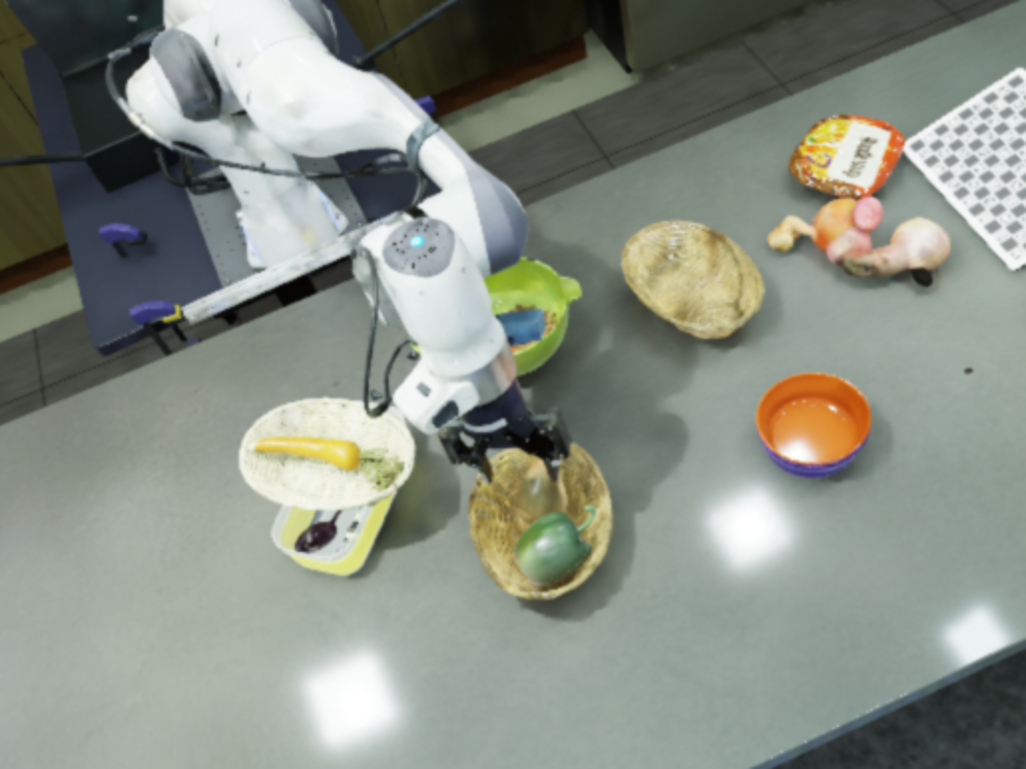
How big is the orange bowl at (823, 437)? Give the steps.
Actual span ~ 14.0 cm
Opposite edges: (755, 419), (870, 419)
Apparent span = 870 - 755 = 115 px
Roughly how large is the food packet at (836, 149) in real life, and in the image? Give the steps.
Actual span ~ 14.7 cm
Opposite edges: (803, 138), (892, 170)
Apparent span = sqrt((892 - 803)**2 + (170 - 138)**2) = 95 px
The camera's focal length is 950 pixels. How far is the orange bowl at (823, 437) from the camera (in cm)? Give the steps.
Distance from the camera = focal length * actual span / apparent span = 950 * 14.0 / 115 = 115.7 cm
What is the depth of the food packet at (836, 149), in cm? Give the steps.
Distance from the camera = focal length * actual span / apparent span = 950 * 14.7 / 95 = 147.0 cm
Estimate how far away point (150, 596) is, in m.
1.271
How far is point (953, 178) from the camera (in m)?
1.411
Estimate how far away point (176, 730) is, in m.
1.166
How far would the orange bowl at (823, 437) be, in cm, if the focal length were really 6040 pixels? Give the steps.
Distance from the camera = focal length * actual span / apparent span = 6040 * 14.0 / 115 = 735.3 cm
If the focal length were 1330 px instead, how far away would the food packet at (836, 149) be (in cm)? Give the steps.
Distance from the camera = focal length * actual span / apparent span = 1330 * 14.7 / 95 = 205.8 cm
